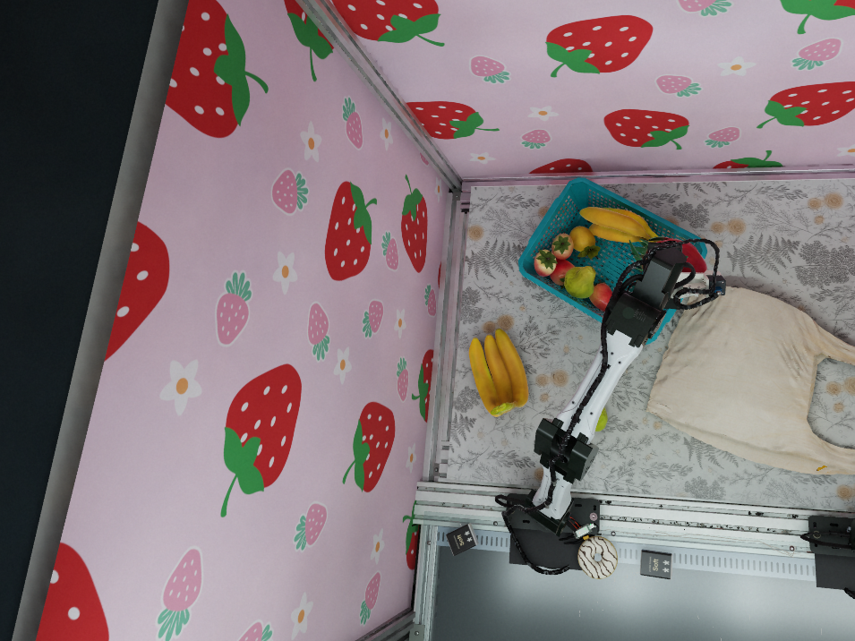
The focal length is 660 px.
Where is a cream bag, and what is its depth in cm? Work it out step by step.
Pixel: (751, 359)
Opposite edges: (751, 460), (806, 313)
Span in the image = sqrt((806 - 751)^2 + (460 - 313)^2) = 157 px
Actual span ≈ 32.5 cm
Distance = focal length * actual span / span in the image = 660 * 32.5 / 157 = 136.6 cm
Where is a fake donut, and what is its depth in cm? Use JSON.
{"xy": [606, 551], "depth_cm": 133.9}
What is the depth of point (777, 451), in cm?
134.2
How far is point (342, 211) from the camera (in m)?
1.12
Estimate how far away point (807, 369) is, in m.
1.34
